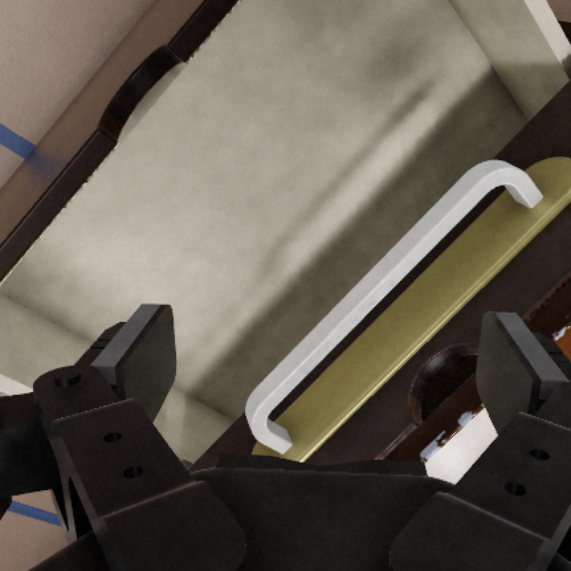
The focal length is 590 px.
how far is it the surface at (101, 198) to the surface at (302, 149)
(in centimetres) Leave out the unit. 12.3
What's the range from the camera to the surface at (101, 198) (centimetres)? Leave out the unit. 33.9
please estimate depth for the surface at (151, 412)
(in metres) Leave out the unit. 0.135
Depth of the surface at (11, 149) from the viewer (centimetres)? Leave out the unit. 32.6
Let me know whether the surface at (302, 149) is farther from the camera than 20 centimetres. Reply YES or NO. YES
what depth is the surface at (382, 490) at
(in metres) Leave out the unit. 0.081
